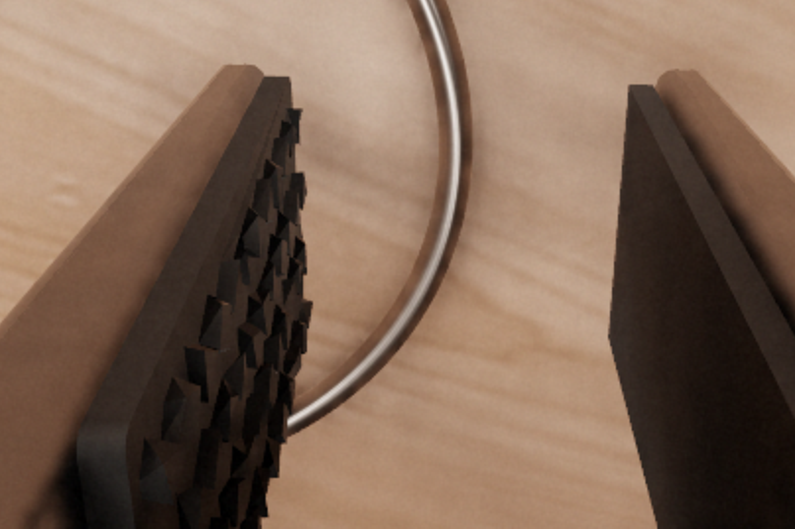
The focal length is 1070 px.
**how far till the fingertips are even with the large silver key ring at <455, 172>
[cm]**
1.9 cm along the approach axis.

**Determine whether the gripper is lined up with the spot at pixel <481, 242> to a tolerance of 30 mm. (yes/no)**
yes

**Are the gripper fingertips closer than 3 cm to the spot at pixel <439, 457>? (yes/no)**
no

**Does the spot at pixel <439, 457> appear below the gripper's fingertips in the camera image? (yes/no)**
Yes.

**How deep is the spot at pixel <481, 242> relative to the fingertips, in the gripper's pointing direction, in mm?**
Something like 23 mm.

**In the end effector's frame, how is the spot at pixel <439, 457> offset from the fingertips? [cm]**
It's 0.2 cm left, 4.4 cm down and 2.3 cm forward in the gripper's frame.

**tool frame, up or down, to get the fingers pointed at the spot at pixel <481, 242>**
Move down.

